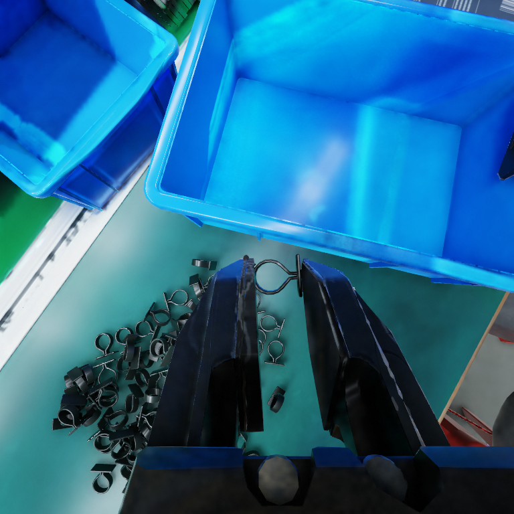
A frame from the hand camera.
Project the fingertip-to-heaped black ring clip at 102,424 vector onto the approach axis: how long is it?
0.019 m
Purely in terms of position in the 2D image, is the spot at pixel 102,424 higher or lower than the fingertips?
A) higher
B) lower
B) lower
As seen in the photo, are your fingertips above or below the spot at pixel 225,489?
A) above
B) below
A) above
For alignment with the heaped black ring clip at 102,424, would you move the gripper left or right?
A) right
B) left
B) left
